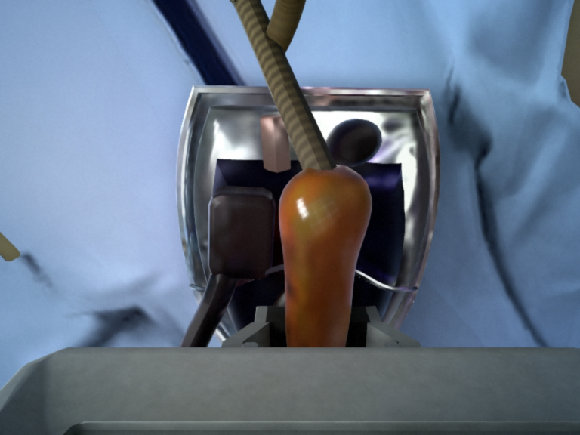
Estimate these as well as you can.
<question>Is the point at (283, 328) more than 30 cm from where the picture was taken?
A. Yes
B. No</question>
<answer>B</answer>
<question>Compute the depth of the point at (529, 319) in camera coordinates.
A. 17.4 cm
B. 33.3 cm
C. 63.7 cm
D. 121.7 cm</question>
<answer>B</answer>
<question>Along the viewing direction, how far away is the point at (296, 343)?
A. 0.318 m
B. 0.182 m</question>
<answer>B</answer>
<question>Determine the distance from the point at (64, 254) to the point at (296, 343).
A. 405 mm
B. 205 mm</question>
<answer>B</answer>
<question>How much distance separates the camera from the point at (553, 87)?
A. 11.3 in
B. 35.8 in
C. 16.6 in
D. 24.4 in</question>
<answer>A</answer>
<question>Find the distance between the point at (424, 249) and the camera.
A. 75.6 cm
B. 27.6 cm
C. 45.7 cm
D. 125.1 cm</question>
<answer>B</answer>
